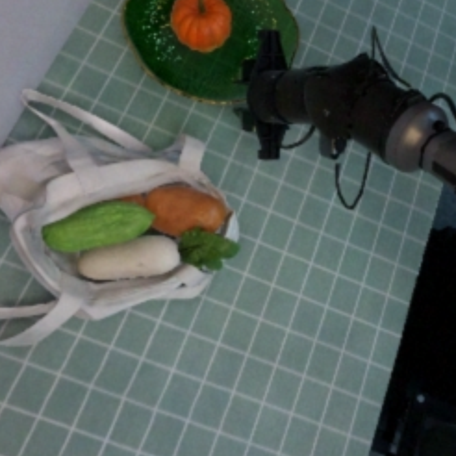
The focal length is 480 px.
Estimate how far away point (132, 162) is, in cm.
56.4
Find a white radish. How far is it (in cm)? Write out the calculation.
Location: (147, 256)
Endpoints: (78, 259), (239, 244)
Apparent size = √((239 − 78)² + (259 − 244)²) = 162 px
True size ≈ 18.4 cm
Depth = focal length × true size ÷ apparent size = 480 × 18.4 ÷ 162 = 54.5 cm
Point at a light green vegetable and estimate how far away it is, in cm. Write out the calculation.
Location: (76, 236)
Endpoints: (42, 236), (153, 213)
Apparent size = √((153 − 42)² + (236 − 213)²) = 113 px
True size ≈ 12.1 cm
Depth = focal length × true size ÷ apparent size = 480 × 12.1 ÷ 113 = 51.4 cm
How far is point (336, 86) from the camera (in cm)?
40.3
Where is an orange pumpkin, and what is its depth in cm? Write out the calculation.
Location: (206, 21)
Endpoints: (171, 20), (231, 20)
Apparent size = 231 − 171 = 60 px
True size ≈ 8.3 cm
Depth = focal length × true size ÷ apparent size = 480 × 8.3 ÷ 60 = 66.4 cm
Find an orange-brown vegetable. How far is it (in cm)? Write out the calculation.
Location: (206, 212)
Endpoints: (150, 211), (226, 211)
Apparent size = 226 − 150 = 76 px
True size ≈ 8.7 cm
Depth = focal length × true size ÷ apparent size = 480 × 8.7 ÷ 76 = 54.9 cm
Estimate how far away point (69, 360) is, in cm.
56.0
